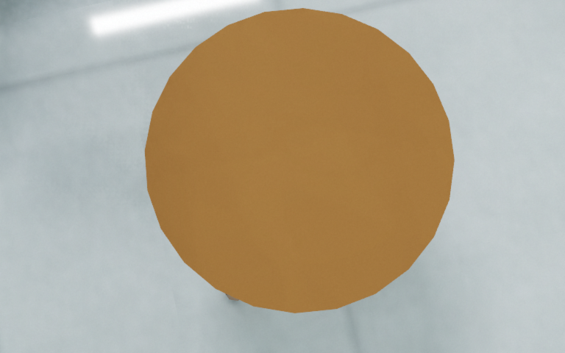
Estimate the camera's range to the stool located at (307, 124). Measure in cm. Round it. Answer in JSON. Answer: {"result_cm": 63}
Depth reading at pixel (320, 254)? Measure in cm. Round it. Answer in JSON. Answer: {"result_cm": 61}
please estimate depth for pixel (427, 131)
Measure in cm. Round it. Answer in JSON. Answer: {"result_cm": 63}
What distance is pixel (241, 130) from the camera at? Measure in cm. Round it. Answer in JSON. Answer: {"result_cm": 63}
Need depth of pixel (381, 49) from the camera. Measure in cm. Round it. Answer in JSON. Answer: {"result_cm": 64}
